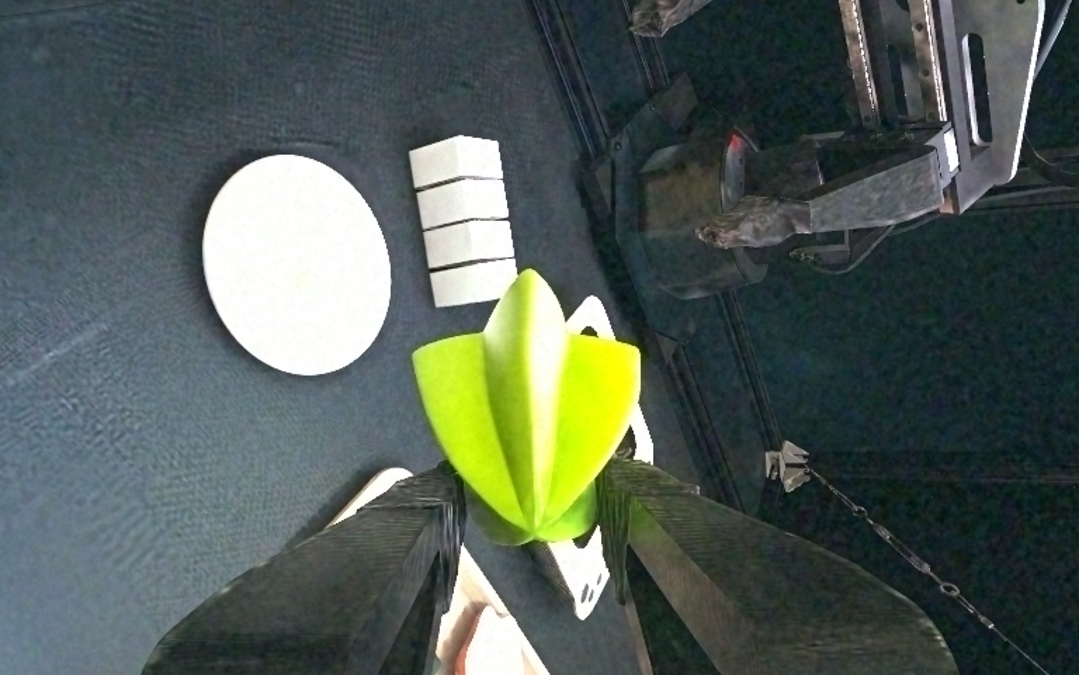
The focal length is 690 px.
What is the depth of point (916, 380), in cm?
76.7
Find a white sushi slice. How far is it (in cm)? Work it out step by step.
Position in the image: (454, 243)
Edges: (425, 250), (511, 236)
Span in pixels = sqrt((511 - 425)^2 + (250 - 236)^2) = 87 px
Real span: about 5.0 cm
Distance = focal length * real span / span in pixels = 690 * 5.0 / 87 = 39.7 cm
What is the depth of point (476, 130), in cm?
45.0
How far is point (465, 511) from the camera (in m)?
0.138
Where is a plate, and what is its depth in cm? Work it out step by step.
Position in the image: (318, 296)
Edges: (245, 164), (346, 365)
Span in pixels = sqrt((346 - 245)^2 + (365 - 164)^2) = 225 px
Real span: about 9.9 cm
Distance = focal length * real span / span in pixels = 690 * 9.9 / 225 = 30.4 cm
